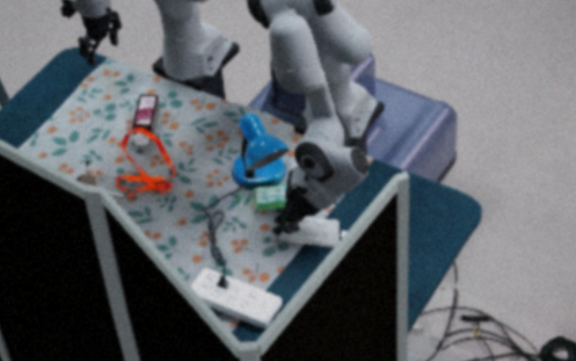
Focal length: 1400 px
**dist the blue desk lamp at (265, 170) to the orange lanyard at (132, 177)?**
0.37 metres

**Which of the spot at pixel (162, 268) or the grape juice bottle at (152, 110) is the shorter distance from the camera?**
The spot at pixel (162, 268)

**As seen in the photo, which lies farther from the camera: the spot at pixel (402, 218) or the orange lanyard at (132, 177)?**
The orange lanyard at (132, 177)

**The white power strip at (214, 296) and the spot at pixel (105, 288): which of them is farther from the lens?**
The white power strip at (214, 296)

